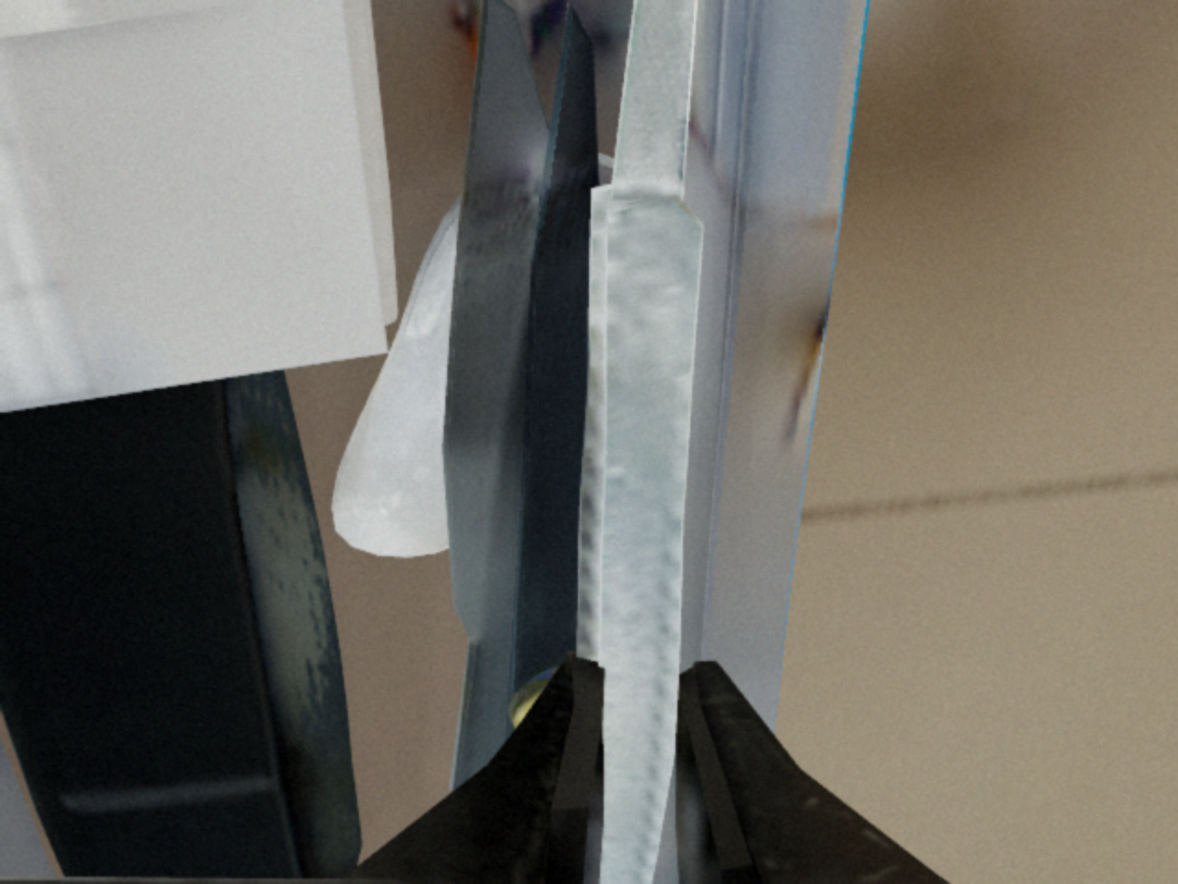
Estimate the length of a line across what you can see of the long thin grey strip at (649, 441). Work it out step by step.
True size ~ 1.1 cm
Endpoints: (583, 439), (688, 443)
Size in the image = sqrt((688 - 583)**2 + (443 - 439)**2) = 105 px
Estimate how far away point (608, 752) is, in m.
0.145
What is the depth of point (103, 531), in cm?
14.9
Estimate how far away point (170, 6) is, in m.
0.098
